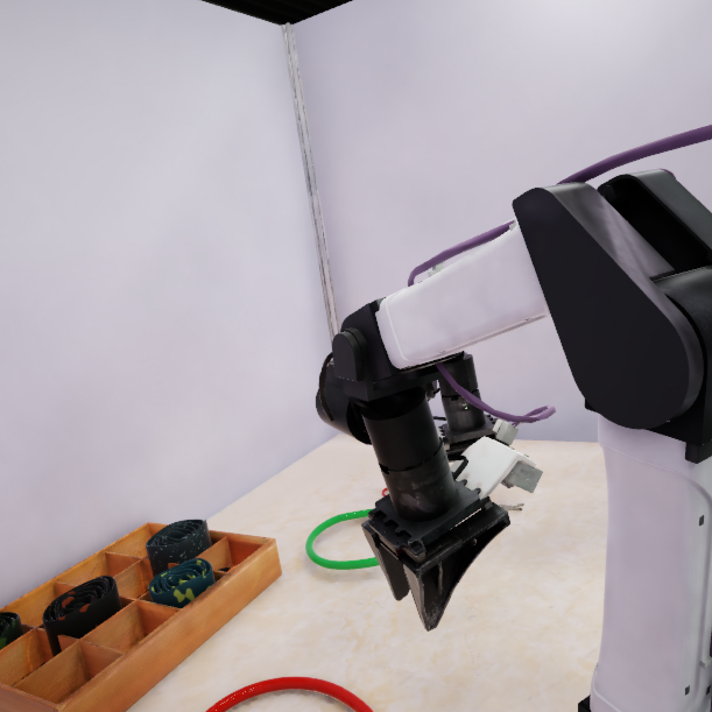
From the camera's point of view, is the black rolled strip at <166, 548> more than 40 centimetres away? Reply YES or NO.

YES

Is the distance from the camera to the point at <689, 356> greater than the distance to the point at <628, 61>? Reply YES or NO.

NO

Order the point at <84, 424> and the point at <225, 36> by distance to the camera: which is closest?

point at <84, 424>

